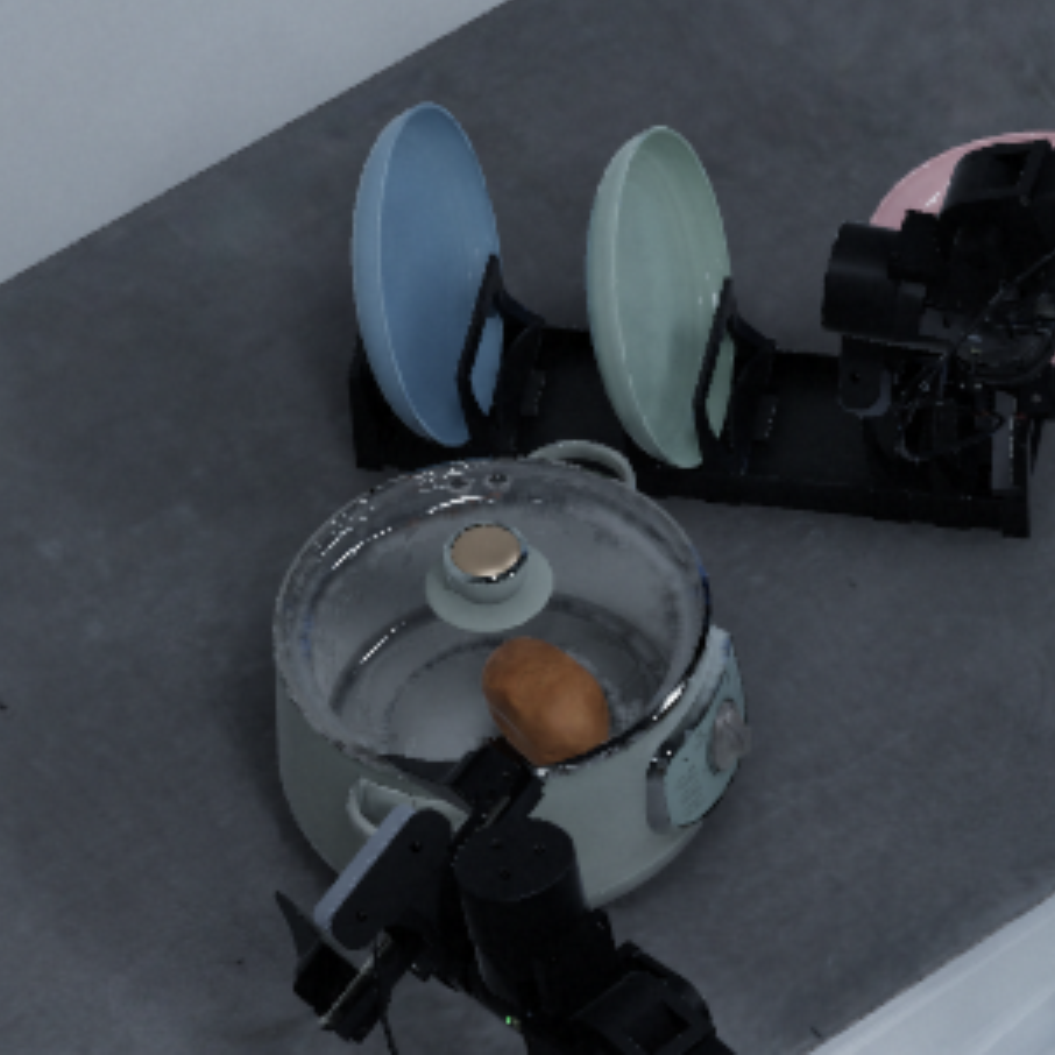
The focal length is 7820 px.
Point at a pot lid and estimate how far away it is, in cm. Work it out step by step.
Position in the image: (406, 655)
Endpoints: (276, 610), (708, 620)
Size in the image = √((708 - 276)² + (620 - 610)²) = 432 px
Real size ≈ 23.7 cm
Depth = focal length × real size / size in the image = 7820 × 23.7 / 432 = 429.0 cm
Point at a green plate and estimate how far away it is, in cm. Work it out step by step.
Position in the image: (648, 186)
Endpoints: (658, 125), (658, 460)
Size in the image = 460 - 125 = 335 px
Real size ≈ 19.9 cm
Depth = focal length × real size / size in the image = 7820 × 19.9 / 335 = 464.5 cm
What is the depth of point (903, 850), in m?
4.32
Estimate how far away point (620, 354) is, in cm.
439.5
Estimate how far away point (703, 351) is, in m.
4.57
